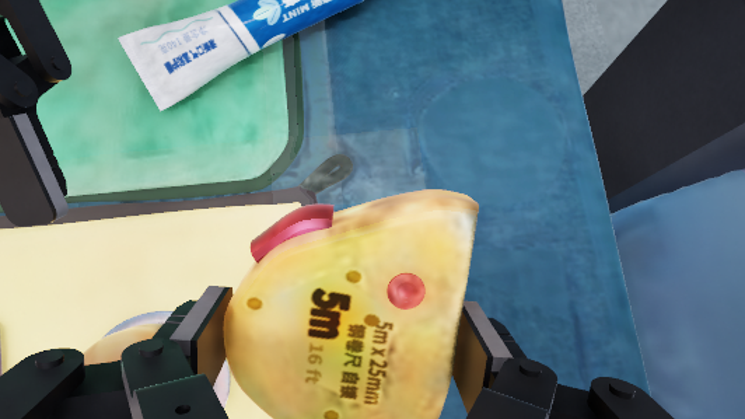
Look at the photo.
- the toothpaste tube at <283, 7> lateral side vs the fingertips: left
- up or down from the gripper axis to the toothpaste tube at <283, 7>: up
